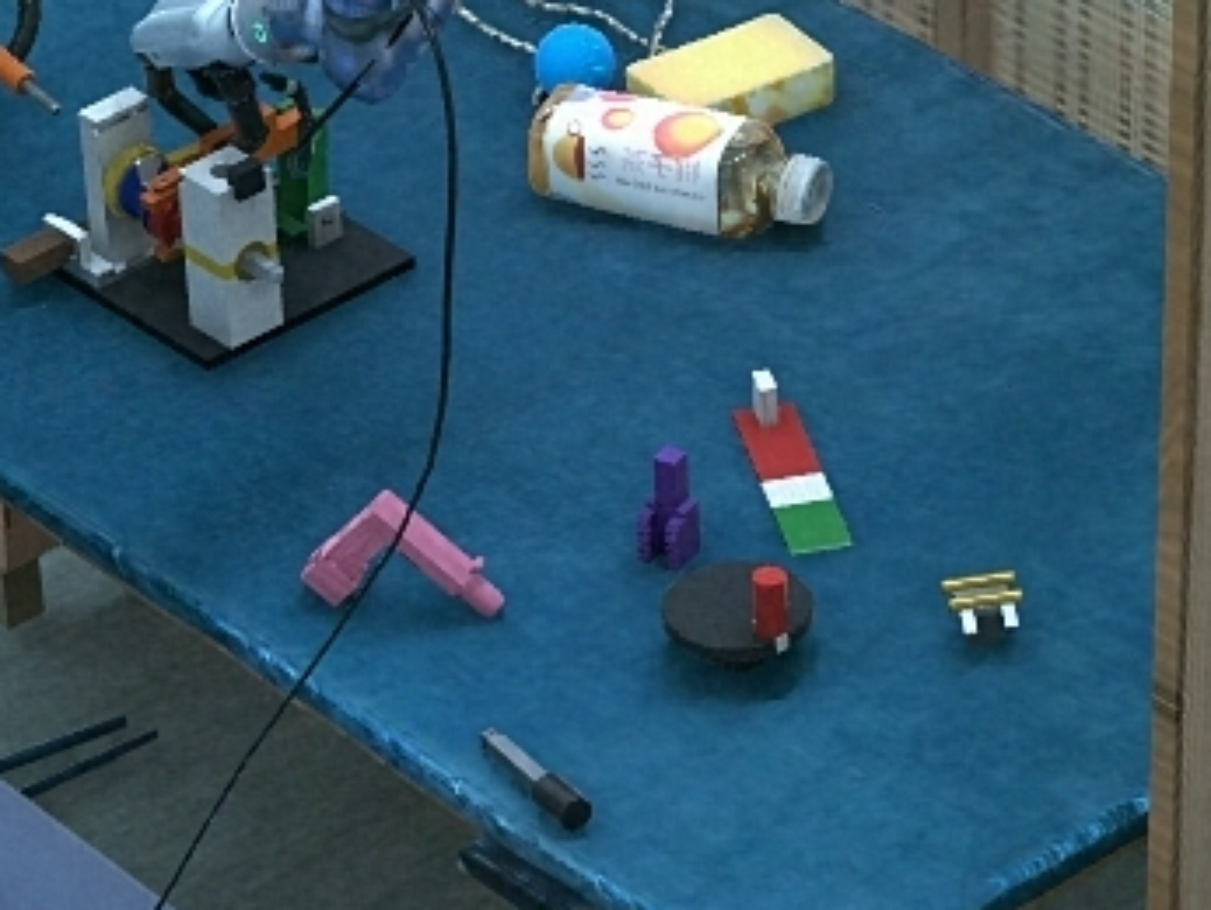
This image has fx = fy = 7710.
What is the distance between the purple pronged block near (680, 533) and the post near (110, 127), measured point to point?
0.47 m
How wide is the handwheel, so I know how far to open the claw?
0.08 m
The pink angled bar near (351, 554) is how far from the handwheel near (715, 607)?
0.21 m
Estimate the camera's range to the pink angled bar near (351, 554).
4.31 m
